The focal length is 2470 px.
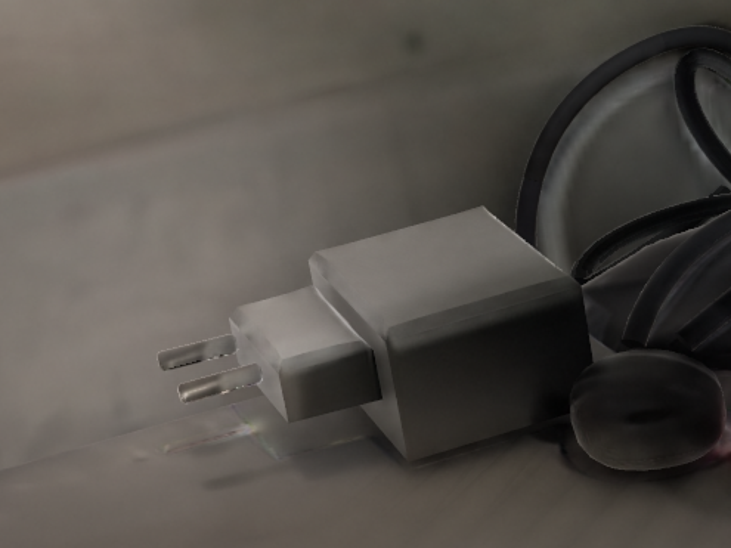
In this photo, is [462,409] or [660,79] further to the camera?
[660,79]

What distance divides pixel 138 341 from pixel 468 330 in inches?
4.05

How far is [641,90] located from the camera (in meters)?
0.537

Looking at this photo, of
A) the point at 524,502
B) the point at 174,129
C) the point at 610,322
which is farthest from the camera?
the point at 174,129

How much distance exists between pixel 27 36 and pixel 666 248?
135 mm

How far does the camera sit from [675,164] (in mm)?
545

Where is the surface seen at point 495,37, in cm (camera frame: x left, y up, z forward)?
(-2.8, 5.0, 52.4)

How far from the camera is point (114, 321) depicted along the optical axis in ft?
1.709

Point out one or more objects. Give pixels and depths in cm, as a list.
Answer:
- white charger plug [427, 315]: 44.4 cm

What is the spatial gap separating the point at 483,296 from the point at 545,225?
96mm

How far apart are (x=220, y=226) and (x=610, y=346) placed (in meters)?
0.102

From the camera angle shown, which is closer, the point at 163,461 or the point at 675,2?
the point at 163,461

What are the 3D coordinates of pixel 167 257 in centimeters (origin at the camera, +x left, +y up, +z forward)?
(4.2, 0.3, 52.0)

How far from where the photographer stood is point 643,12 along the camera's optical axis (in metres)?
0.531

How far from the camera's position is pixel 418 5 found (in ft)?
1.697

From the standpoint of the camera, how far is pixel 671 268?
1.493 ft

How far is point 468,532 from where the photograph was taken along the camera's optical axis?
426mm

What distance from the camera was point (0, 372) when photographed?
51.8 cm
